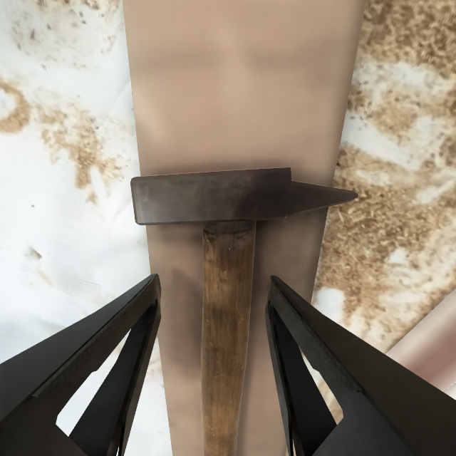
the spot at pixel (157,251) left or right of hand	left
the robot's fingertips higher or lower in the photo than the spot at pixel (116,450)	higher
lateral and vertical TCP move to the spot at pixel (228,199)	right: 8 mm / up: 43 mm
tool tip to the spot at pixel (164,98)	93 mm
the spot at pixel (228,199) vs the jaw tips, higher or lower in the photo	higher
